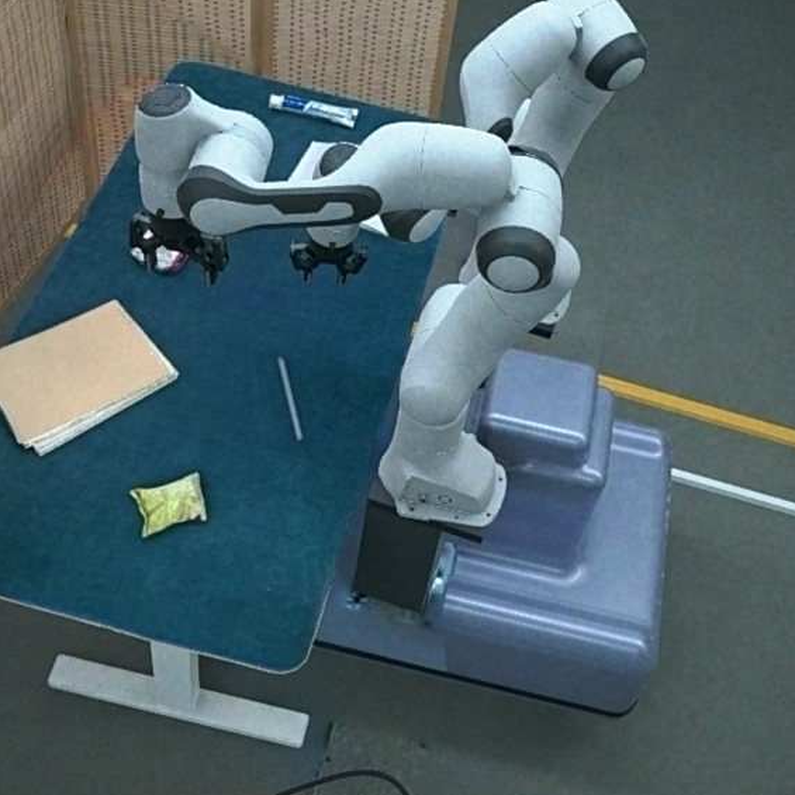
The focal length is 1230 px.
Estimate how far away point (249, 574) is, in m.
2.035
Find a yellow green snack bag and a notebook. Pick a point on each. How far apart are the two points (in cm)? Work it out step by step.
Yellow green snack bag: pixel (189, 500), depth ≈ 208.4 cm
Notebook: pixel (89, 422), depth ≈ 218.1 cm
Gap in the image plane ≈ 23.0 cm
Depth gap = 218.1 − 208.4 = 9.7 cm
Distance = √(gap in the image plane² + depth gap²) = √(23.0² + 9.7²) = 25.0 cm
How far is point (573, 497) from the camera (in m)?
2.323
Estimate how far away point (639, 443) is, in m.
2.717
